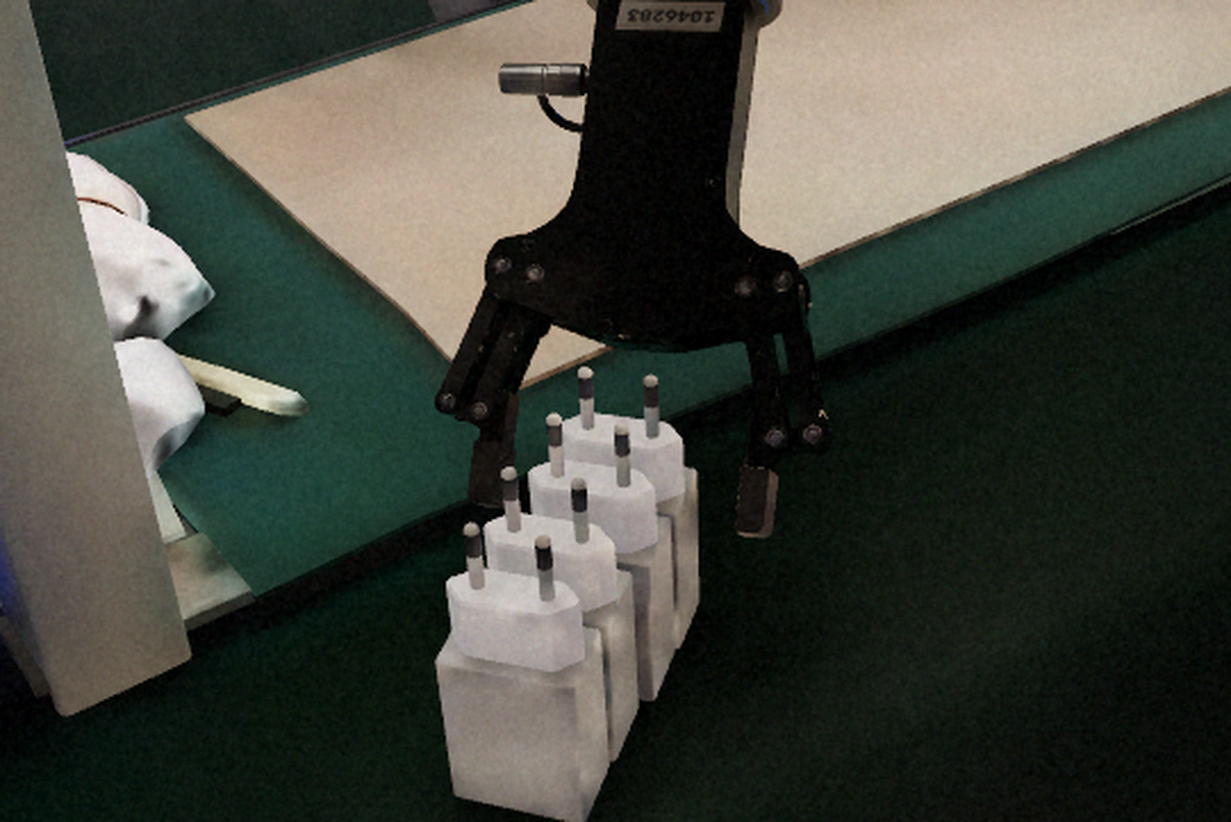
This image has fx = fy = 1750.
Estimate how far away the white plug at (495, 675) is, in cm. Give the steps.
Actual size ≈ 4.2 cm
Endpoints: (437, 679), (602, 669)
Size in the image = √((602 - 437)² + (679 - 669)²) = 165 px
Depth = focal length · actual size / size in the image = 1750 · 4.2 / 165 = 44.5 cm
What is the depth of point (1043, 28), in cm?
77.9
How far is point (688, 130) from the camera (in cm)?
48.8
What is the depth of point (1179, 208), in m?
0.666
